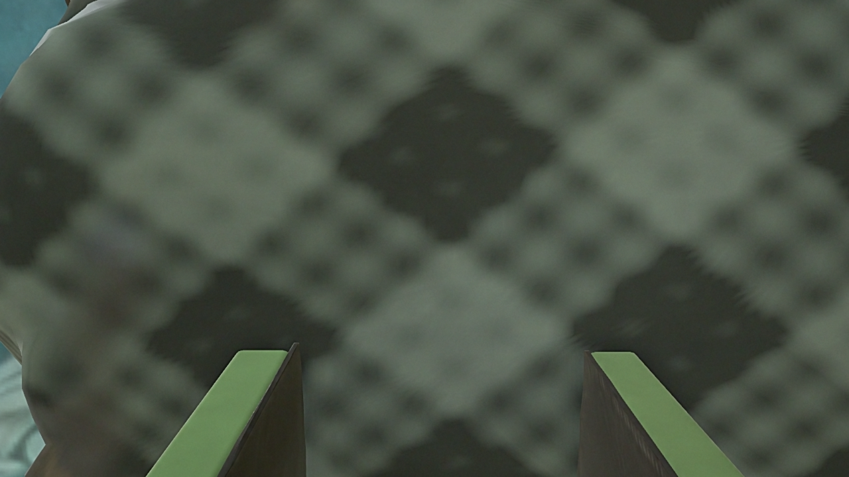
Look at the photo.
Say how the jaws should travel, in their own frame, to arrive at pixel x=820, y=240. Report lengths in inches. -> 2.2 inches to the right, 1.0 inches up, 0.2 inches forward
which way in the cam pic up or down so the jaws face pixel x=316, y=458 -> Down
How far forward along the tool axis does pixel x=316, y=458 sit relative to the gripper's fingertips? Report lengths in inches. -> Roughly 0.3 inches
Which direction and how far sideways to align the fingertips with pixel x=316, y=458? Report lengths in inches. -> 0.8 inches to the left
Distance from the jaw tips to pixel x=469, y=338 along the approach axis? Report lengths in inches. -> Roughly 0.2 inches
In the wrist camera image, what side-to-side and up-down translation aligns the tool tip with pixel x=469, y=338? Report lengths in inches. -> 0.2 inches to the right, 0.4 inches up
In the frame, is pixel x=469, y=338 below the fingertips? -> No
